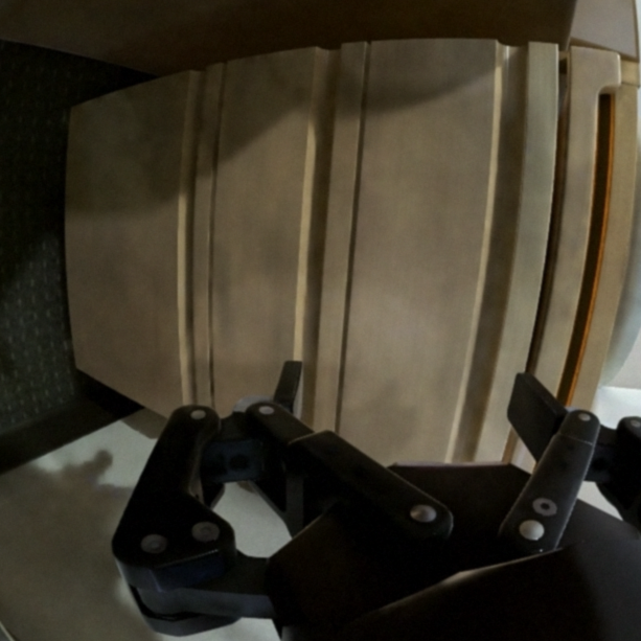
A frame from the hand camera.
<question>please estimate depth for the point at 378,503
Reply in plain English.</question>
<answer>From the lens, the point at 378,503 is about 3 in away.</answer>
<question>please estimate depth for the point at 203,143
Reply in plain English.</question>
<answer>From the lens, the point at 203,143 is about 14 in away.</answer>
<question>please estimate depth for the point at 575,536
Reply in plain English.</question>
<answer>From the lens, the point at 575,536 is about 3 in away.</answer>
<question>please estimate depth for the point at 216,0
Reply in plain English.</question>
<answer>From the lens, the point at 216,0 is about 13 in away.</answer>
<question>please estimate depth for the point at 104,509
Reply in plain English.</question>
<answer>From the lens, the point at 104,509 is about 17 in away.</answer>
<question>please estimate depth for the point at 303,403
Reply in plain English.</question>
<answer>From the lens, the point at 303,403 is about 15 in away.</answer>
